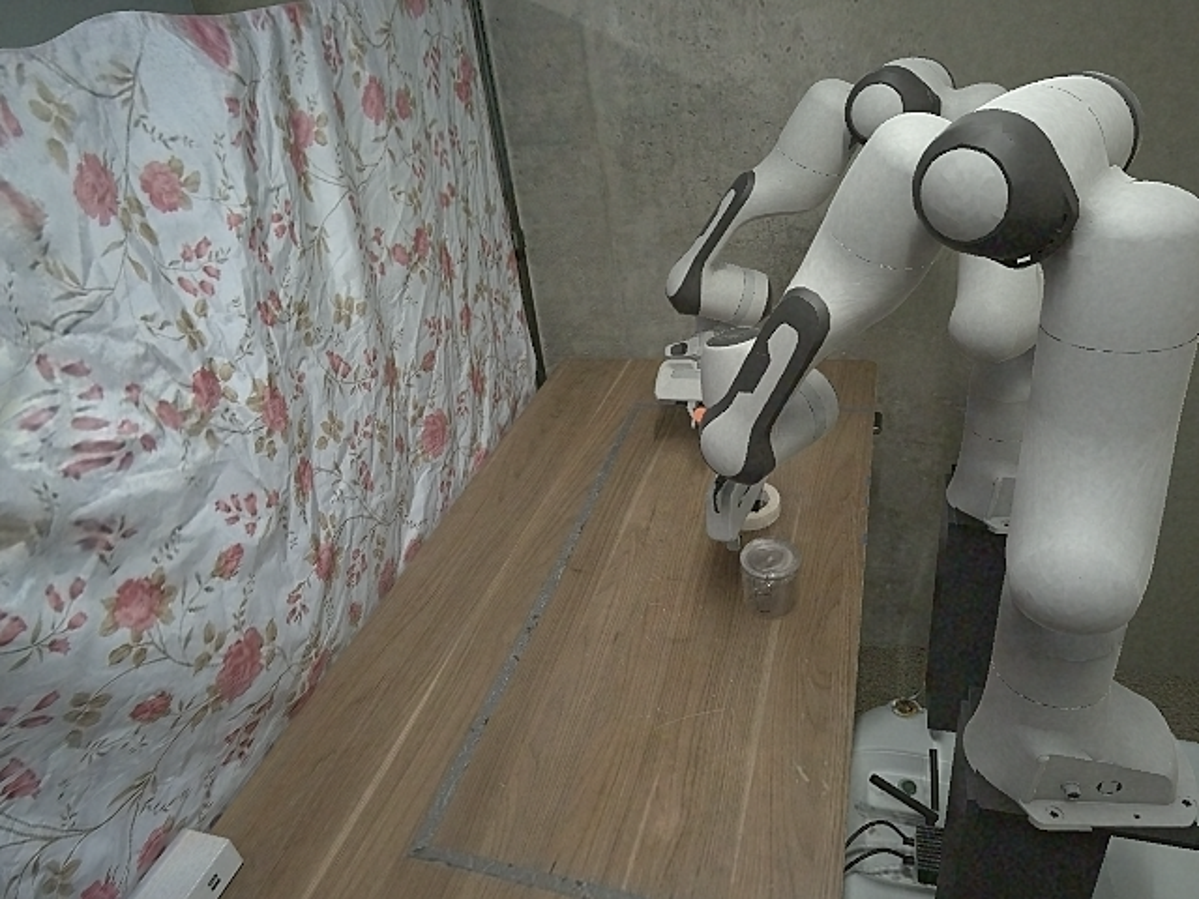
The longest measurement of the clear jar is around twelve centimetres.
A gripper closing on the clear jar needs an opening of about eight centimetres.
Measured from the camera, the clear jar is one hundred twelve centimetres away.
